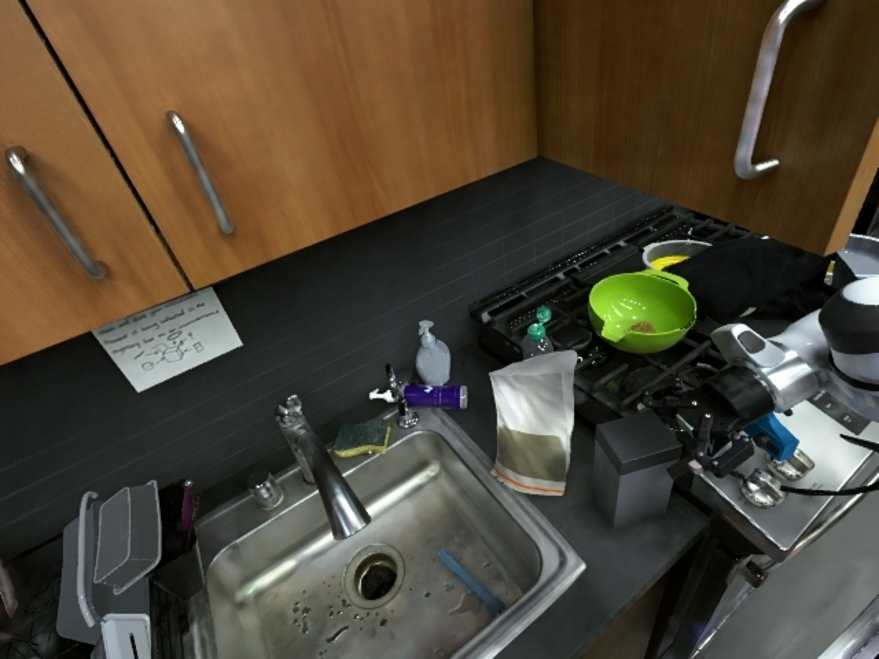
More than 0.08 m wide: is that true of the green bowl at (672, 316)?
yep
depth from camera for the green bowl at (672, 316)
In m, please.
0.847 m
